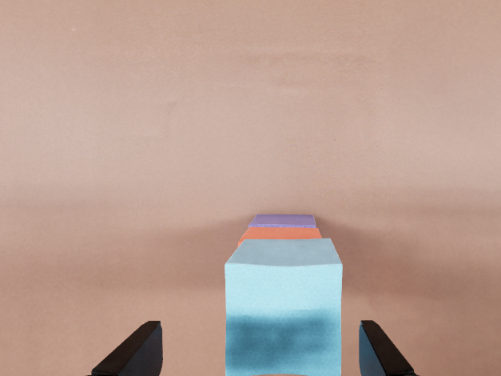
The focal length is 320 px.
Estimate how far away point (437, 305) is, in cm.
34.0
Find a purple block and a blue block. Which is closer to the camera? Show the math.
Purple block: pixel (266, 220), depth ≈ 30.4 cm
Blue block: pixel (295, 325), depth ≈ 16.3 cm
Comparison: 16.3 < 30.4
Answer: blue block
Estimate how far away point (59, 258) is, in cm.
35.3
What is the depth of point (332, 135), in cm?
33.6
